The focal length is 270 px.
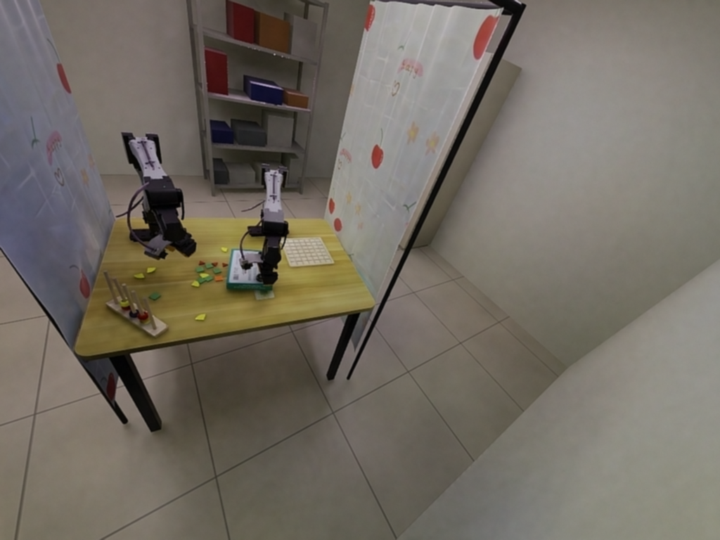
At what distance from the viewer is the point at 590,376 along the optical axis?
1.273 m

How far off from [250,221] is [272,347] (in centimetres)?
81.2

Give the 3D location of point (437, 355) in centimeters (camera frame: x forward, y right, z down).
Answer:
(204.6, 58.8, 64.6)

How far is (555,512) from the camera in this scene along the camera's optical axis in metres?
0.455

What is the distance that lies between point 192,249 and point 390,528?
1.462 m

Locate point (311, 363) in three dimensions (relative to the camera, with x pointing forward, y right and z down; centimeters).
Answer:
(172.5, -31.2, 59.9)

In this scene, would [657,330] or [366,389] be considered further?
[366,389]

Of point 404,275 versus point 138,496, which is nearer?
point 138,496

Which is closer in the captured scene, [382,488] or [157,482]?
[157,482]

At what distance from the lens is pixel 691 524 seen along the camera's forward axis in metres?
0.263

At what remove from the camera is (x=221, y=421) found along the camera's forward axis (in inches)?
53.63

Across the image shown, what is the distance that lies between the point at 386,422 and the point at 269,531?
72.3 centimetres

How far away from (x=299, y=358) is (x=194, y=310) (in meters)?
0.903

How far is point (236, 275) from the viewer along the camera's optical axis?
3.553 ft

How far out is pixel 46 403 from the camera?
1.235 metres

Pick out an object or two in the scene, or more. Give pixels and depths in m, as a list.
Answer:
- wooden grid board [317,256]: 1.366 m
- wooden peg stacking toy [155,328]: 0.847 m

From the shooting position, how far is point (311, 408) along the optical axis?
1.523 metres

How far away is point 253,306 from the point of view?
1.036 metres
